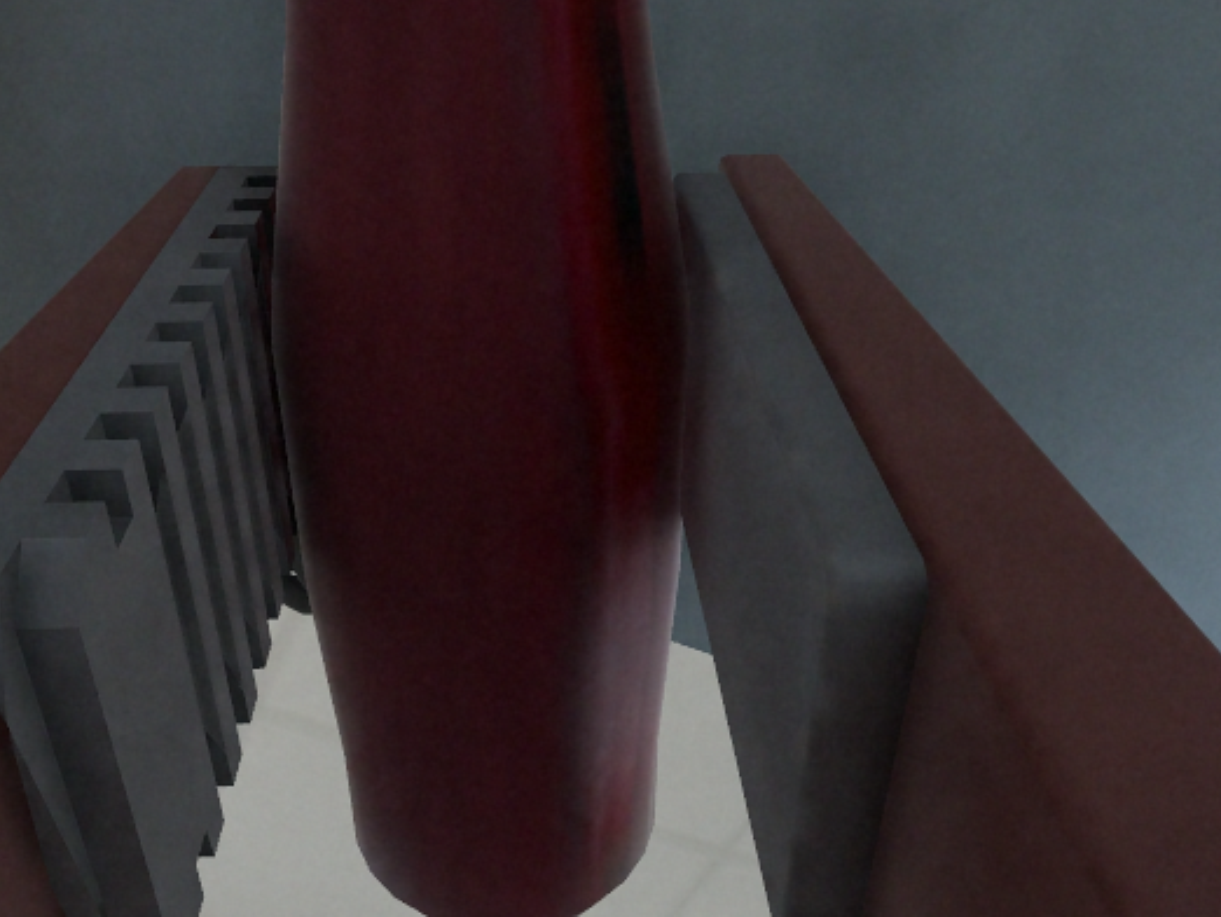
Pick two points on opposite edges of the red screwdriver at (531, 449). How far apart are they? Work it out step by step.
Physical span ≈ 2.2 cm
Edges: (285, 449), (683, 449)
Apparent span = 683 − 285 = 398 px
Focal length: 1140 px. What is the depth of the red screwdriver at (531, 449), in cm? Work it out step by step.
Depth = focal length × physical span ÷ apparent span = 1140 × 2.2 ÷ 398 = 6.3 cm
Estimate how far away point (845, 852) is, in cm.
4.1
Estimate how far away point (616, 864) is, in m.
0.078
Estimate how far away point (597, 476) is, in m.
0.060
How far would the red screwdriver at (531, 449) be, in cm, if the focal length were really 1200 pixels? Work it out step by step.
Depth = focal length × physical span ÷ apparent span = 1200 × 2.2 ÷ 398 = 6.6 cm
